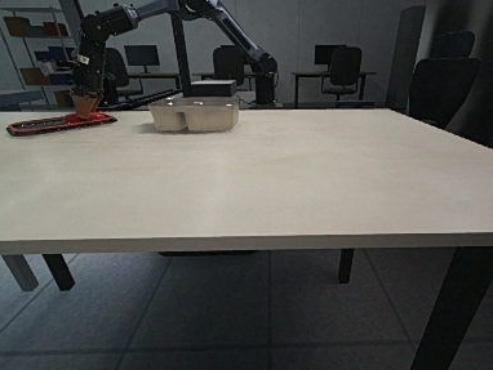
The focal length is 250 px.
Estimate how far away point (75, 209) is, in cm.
29.0
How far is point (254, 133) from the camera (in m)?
0.597
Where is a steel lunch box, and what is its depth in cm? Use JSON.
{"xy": [201, 120], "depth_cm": 59.4}
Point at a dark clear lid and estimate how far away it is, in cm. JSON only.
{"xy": [22, 128], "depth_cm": 63.4}
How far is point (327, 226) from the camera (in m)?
0.258
